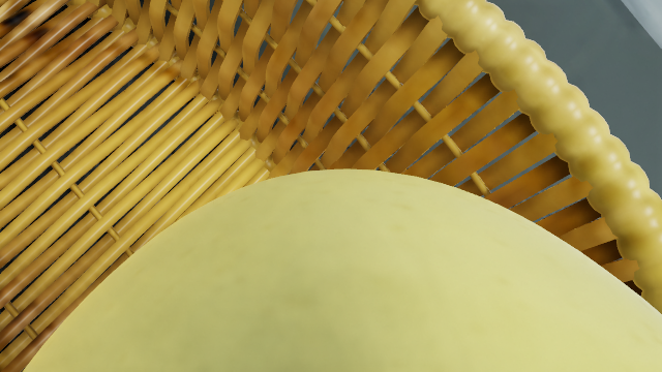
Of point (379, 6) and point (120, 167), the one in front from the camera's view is point (379, 6).
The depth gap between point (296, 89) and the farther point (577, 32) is 0.08 metres.
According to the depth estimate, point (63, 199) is 0.16 metres from the camera.
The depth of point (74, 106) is 0.16 metres.
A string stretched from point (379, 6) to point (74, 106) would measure 0.08 metres.
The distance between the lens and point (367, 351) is 0.05 metres.
